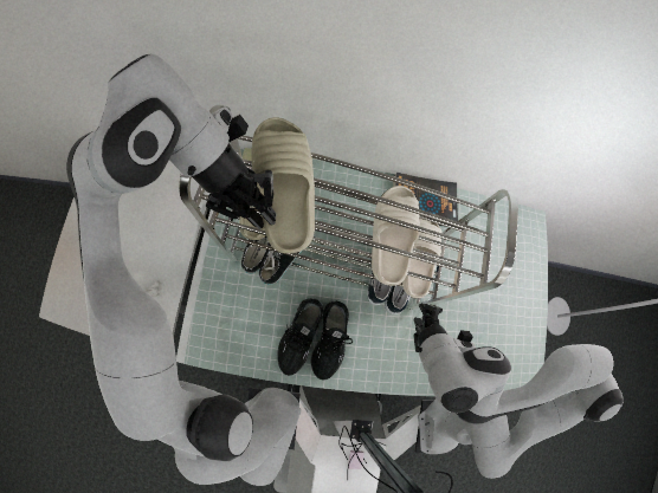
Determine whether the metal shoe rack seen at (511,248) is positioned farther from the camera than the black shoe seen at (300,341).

No.

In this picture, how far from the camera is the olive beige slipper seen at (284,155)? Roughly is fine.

22 inches.

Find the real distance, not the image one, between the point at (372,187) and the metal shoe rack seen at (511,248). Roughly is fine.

29 inches.

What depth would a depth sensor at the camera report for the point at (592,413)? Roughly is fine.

23 inches.

